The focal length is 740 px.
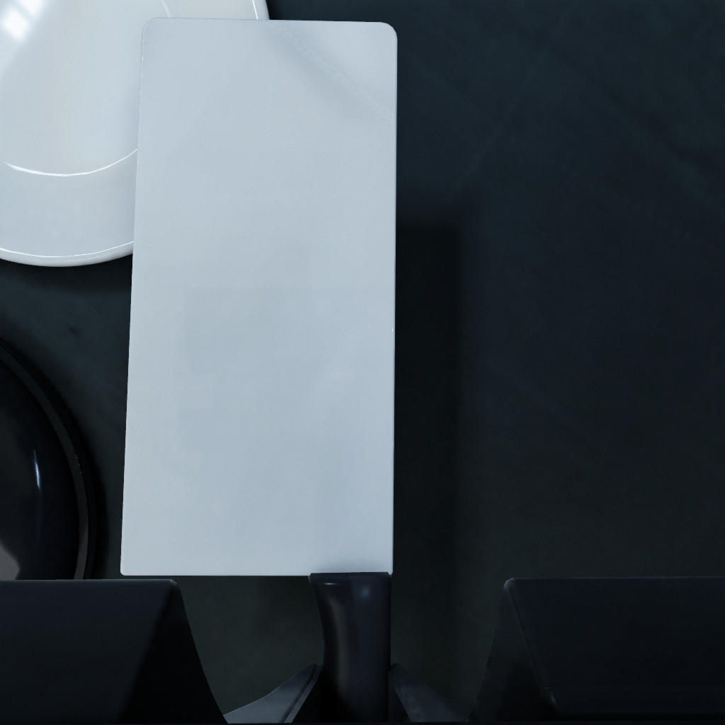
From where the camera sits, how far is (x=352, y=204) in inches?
5.40

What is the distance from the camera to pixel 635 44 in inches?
7.37

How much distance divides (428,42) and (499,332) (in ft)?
0.246

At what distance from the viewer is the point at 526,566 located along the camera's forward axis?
0.196 m

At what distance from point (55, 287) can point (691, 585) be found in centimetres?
17.6

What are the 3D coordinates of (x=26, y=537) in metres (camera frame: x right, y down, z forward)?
(-0.081, 0.042, 0.180)

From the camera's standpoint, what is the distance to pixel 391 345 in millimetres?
139

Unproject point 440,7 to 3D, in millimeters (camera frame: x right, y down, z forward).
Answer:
(19, -89, 186)

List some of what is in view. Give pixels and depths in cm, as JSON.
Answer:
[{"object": "toy cleaver", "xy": [272, 158], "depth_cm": 13.6}]

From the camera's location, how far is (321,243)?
0.450 feet

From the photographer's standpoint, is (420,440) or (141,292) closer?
(141,292)

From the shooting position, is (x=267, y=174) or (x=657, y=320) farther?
(x=657, y=320)

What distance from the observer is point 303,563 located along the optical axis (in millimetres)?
141

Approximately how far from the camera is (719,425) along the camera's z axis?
0.194m

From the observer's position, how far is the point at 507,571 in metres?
0.196

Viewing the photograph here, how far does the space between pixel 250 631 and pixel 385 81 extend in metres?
0.141
